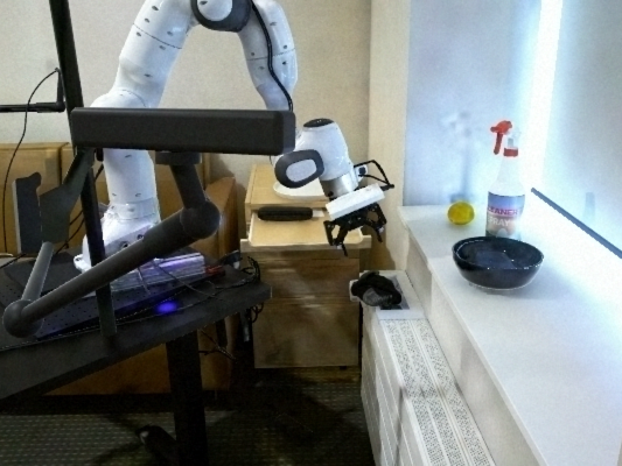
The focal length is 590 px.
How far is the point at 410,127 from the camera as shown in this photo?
5.642 ft

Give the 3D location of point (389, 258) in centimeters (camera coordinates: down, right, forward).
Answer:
(8.7, 26.9, 206.6)

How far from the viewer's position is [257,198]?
2.068 m

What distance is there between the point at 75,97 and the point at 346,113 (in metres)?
1.613

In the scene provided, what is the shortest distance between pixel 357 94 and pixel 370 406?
1304 millimetres

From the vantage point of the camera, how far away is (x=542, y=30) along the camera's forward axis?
1638 millimetres

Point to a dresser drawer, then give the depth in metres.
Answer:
(285, 318), 2.147 metres

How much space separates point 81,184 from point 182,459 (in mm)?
1017

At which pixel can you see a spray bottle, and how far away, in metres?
[509,203], 1.411 metres

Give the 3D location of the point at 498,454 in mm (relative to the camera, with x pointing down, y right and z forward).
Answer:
(370, 312, 1004)

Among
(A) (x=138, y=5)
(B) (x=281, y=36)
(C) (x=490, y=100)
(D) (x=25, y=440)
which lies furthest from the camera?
(A) (x=138, y=5)

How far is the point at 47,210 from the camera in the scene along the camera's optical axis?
996 millimetres

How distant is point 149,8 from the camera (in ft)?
3.930

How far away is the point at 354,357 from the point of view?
2.215 metres

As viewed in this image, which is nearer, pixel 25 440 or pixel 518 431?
pixel 518 431

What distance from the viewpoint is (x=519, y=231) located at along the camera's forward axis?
1.446 meters

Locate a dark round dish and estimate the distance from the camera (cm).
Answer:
(503, 255), 135.9 cm

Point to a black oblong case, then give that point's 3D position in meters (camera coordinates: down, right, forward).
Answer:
[300,211], at (-0.070, -0.035, 1.930)

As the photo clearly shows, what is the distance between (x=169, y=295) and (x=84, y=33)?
4.841 feet

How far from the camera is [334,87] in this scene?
96.10 inches

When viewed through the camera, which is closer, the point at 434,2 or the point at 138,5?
the point at 434,2
